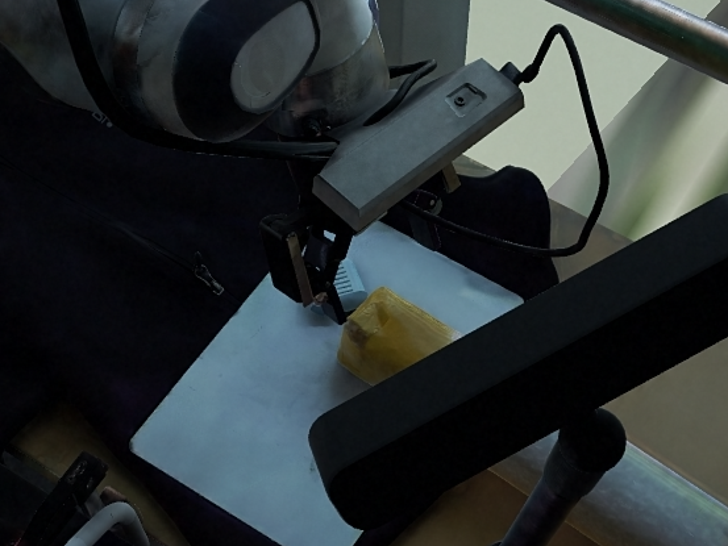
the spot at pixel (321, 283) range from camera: 1005 mm
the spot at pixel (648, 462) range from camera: 1103 mm
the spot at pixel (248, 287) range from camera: 1260 mm
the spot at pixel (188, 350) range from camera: 1220 mm
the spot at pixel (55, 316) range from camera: 1221 mm
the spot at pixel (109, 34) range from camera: 811 mm
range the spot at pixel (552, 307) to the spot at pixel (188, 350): 752 mm
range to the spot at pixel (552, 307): 500 mm
